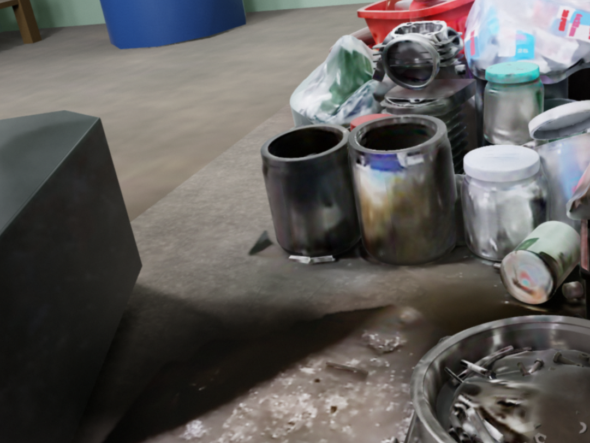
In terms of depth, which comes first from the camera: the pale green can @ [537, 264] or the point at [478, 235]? pale green can @ [537, 264]
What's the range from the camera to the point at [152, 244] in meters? 1.078
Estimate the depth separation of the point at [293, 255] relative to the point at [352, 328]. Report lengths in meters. 0.172
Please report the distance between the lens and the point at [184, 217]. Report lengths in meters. 1.151
